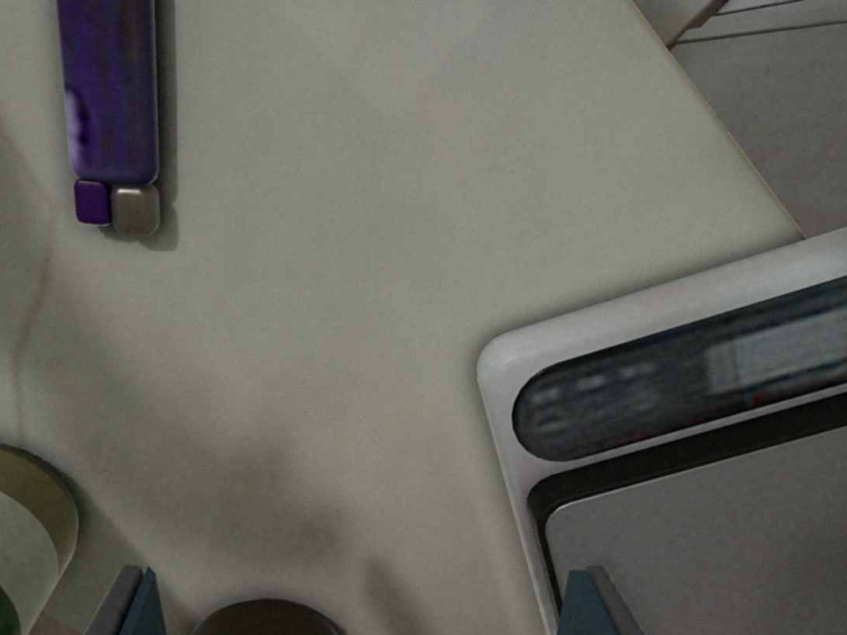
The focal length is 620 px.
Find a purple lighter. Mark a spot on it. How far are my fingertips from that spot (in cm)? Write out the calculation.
Where the fingertips would meet: at (363, 609), depth: about 12.2 cm
Purple lighter: at (124, 154), depth: about 16.9 cm
Ahead = object depth - fingertip depth = 16.9 - 12.2 = 4.7 cm
Right of the fingertips: about -6.5 cm
Down from the fingertips: about -10.6 cm
Distance = sqrt(ahead^2 + right^2 + down^2) = sqrt(4.7^2 + (-6.5)^2 + (-10.6)^2) = 13.3 cm
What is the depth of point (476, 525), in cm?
24.1
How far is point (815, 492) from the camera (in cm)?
19.9
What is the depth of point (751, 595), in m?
0.218
